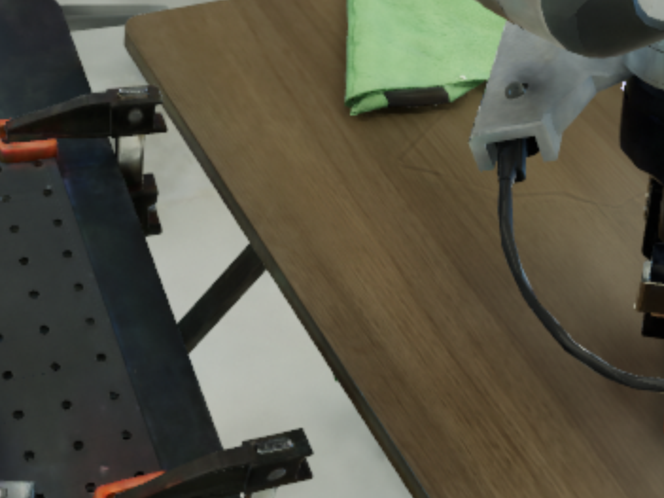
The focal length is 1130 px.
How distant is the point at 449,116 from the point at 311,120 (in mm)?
104

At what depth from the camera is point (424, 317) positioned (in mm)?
690

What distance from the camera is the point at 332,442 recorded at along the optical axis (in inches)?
57.79

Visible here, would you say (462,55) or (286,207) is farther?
(462,55)

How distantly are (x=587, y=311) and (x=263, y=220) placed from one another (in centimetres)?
21.1

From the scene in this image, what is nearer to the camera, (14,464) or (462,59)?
(14,464)

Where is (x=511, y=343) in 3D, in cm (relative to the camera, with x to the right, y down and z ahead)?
(10.8, 5.7, 68.9)

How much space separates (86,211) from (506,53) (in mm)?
274

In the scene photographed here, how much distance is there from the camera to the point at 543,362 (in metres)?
0.68

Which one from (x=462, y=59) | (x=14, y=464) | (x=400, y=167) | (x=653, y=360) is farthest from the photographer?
(x=462, y=59)

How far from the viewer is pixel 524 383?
0.67m

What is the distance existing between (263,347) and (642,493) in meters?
0.96

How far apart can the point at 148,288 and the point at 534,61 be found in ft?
0.83

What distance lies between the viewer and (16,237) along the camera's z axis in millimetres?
644

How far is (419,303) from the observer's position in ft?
2.29

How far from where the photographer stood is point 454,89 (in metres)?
0.84

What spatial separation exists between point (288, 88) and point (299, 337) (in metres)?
0.80

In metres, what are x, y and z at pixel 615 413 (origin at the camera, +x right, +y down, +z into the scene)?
(0.166, 0.096, 0.668)

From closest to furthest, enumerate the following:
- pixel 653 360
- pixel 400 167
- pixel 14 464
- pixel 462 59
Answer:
pixel 14 464 < pixel 653 360 < pixel 400 167 < pixel 462 59

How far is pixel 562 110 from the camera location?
0.52 meters

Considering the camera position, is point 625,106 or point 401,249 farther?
point 401,249

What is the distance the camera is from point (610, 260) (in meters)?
0.76

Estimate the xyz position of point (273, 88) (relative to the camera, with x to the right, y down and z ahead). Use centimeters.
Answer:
(-4.2, -11.4, 81.1)
